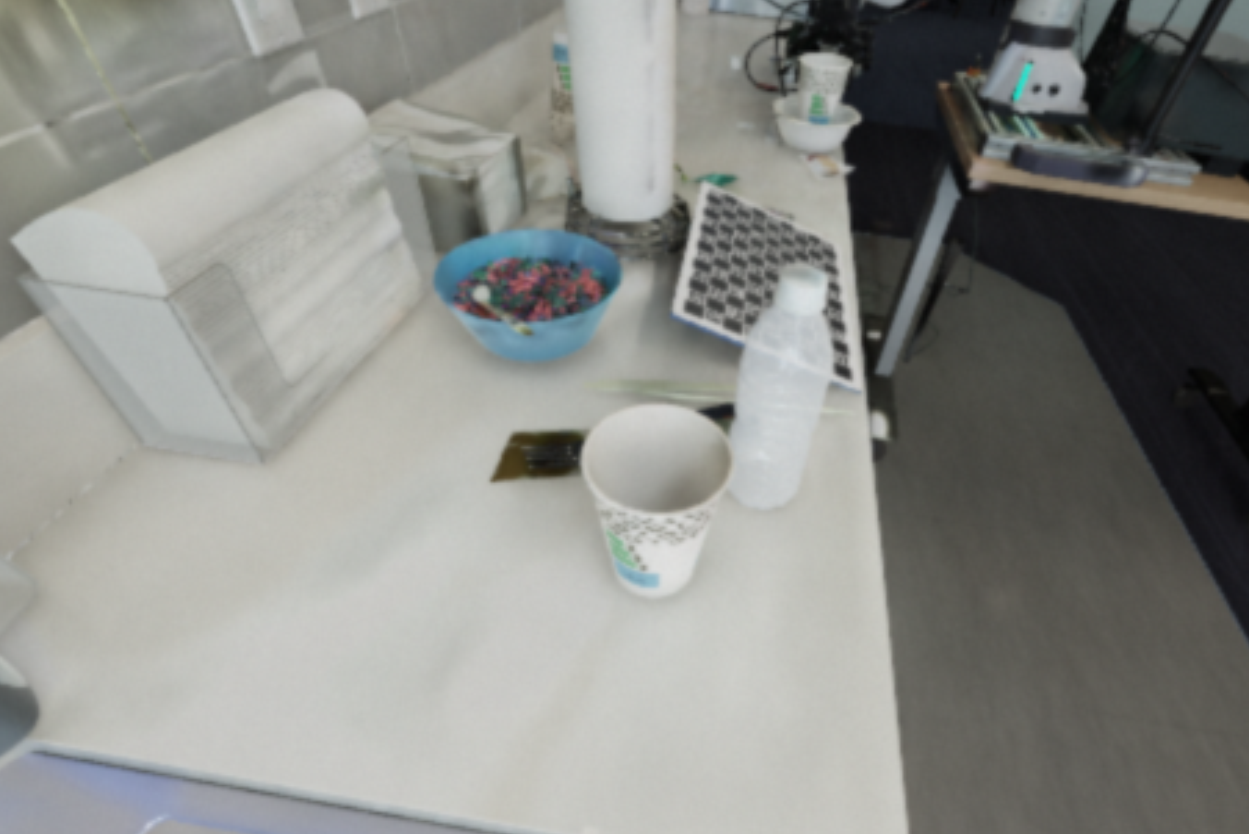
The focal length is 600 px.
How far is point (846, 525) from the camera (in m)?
0.47
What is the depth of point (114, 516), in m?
0.42
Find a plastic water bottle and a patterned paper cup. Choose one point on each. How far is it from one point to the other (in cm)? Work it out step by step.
Plastic water bottle: at (787, 344), depth ≈ 36.5 cm
Patterned paper cup: at (682, 483), depth ≈ 41.6 cm
Difference across the image ≈ 11.1 cm
Depth difference = 41.6 − 36.5 = 5.1 cm
Straight-line distance = √(difference across the image² + depth difference²) = √(11.1² + 5.1²) = 12.2 cm
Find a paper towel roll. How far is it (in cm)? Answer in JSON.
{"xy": [638, 187], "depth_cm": 69.6}
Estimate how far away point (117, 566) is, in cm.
39.6
